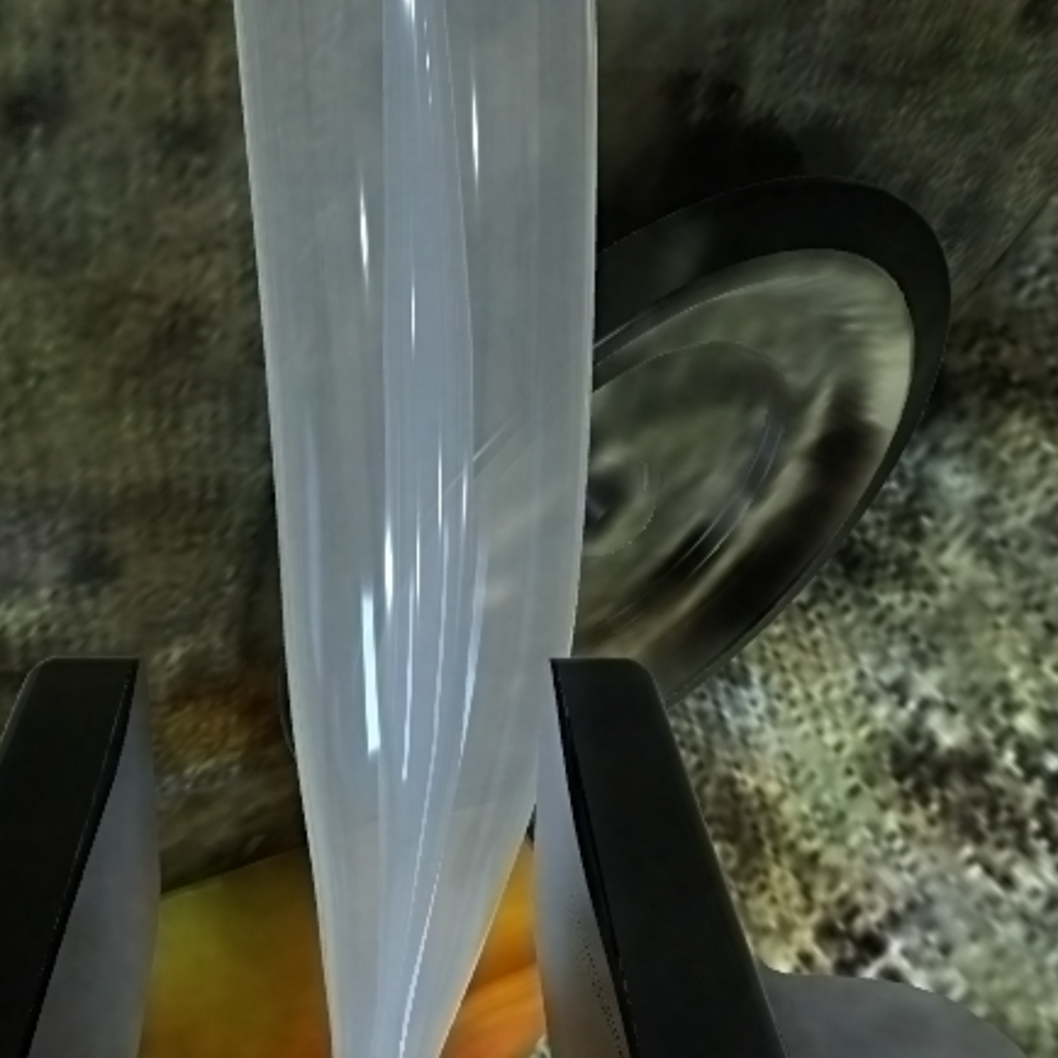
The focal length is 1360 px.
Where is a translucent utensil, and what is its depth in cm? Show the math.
Position in the image: (422, 479)
Opposite edges: (273, 474), (587, 466)
Size in pixels = sqrt((587 - 273)^2 + (474 - 466)^2) = 314 px
True size: about 2.0 cm
Depth = focal length * true size / size in pixels = 1360 * 2.0 / 314 = 8.7 cm
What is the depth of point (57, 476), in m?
0.11
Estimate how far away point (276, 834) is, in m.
0.17
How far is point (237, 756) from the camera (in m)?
0.15
